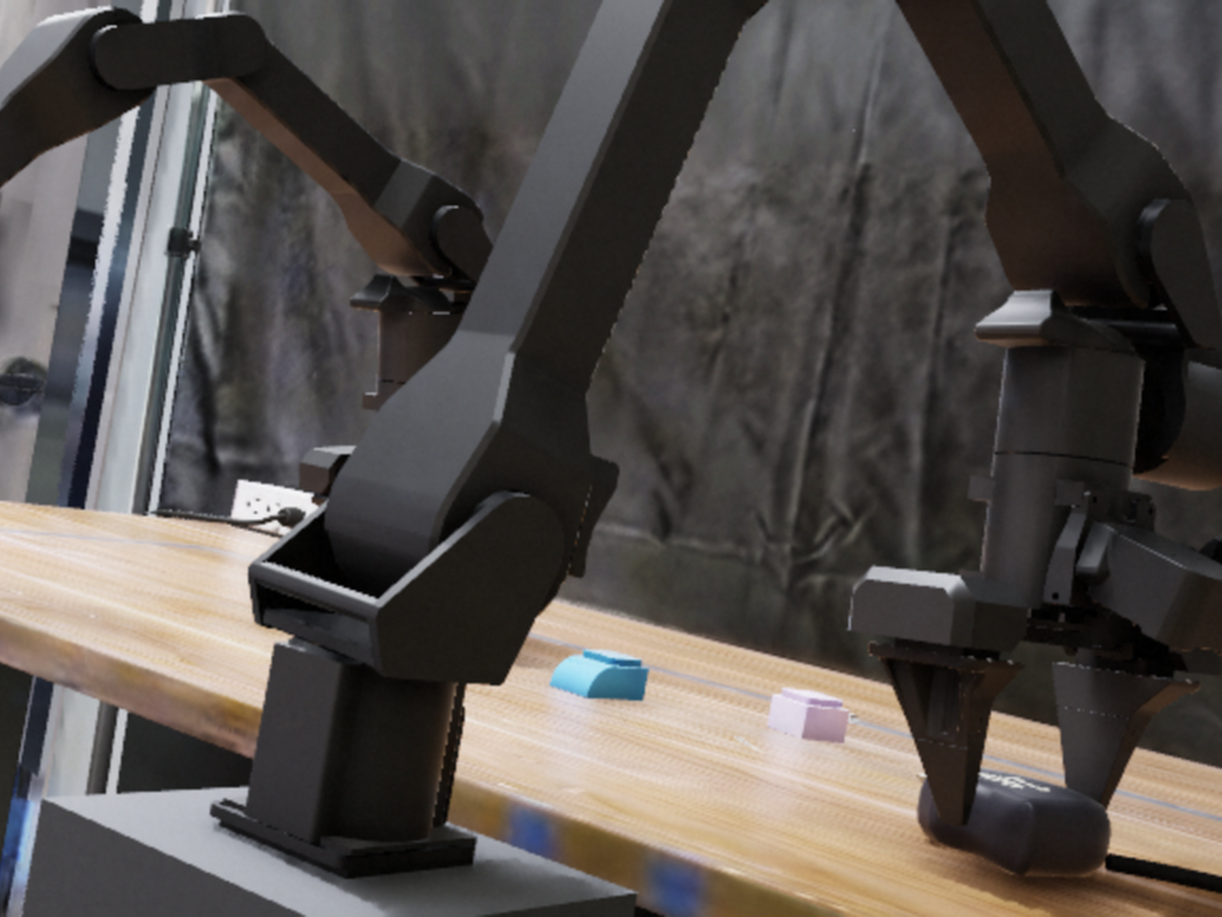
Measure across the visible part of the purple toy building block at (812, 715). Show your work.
Actual span ≈ 4.5 cm
Edges: (770, 707), (848, 723)
Span in pixels = √((848 - 770)² + (723 - 707)²) = 80 px
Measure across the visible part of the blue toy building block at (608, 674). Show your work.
Actual span ≈ 5.5 cm
Edges: (554, 671), (646, 677)
Span in pixels = √((646 - 554)² + (677 - 671)²) = 92 px
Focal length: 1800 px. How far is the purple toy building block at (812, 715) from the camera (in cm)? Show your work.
Distance from the camera = focal length × actual span / span in pixels = 1800 × 4.5 / 80 = 101.2 cm
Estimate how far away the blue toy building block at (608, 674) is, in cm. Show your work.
Distance from the camera = focal length × actual span / span in pixels = 1800 × 5.5 / 92 = 107.6 cm
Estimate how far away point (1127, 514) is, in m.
0.753
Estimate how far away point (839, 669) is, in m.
1.444
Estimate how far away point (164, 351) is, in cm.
193.7
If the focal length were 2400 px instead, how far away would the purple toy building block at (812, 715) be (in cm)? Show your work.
Distance from the camera = focal length × actual span / span in pixels = 2400 × 4.5 / 80 = 135.0 cm
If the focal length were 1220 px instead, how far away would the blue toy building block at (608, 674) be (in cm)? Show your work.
Distance from the camera = focal length × actual span / span in pixels = 1220 × 5.5 / 92 = 72.9 cm
